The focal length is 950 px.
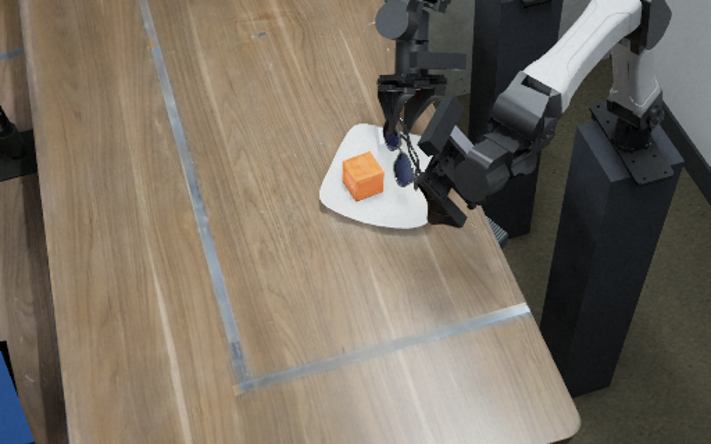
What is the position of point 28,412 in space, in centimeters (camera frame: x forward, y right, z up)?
(159.4, -55.0, -32.1)

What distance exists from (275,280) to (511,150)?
0.507 metres

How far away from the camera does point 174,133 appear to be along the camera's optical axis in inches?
69.85

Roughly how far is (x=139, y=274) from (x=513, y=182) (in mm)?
1160

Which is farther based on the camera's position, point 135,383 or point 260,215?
point 260,215

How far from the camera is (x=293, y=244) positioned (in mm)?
1604

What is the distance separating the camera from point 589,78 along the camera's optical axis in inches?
117.85

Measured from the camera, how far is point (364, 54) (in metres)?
1.870

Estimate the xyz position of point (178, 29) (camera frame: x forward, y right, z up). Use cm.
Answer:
(194.8, -36.4, 39.5)

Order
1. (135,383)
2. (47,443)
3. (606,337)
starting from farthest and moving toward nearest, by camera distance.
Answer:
1. (606,337)
2. (47,443)
3. (135,383)

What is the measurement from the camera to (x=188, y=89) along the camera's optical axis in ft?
6.044

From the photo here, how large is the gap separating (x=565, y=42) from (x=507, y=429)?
55.9cm

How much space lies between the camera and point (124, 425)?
1424 mm

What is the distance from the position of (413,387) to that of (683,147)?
162.2 centimetres

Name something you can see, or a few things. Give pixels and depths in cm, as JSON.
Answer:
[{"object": "dark grey sunglasses", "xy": [407, 171], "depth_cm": 158.7}, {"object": "orange cube", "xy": [361, 179], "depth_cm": 159.8}]

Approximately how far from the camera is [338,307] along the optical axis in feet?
5.003

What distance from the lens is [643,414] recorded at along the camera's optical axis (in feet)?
7.576
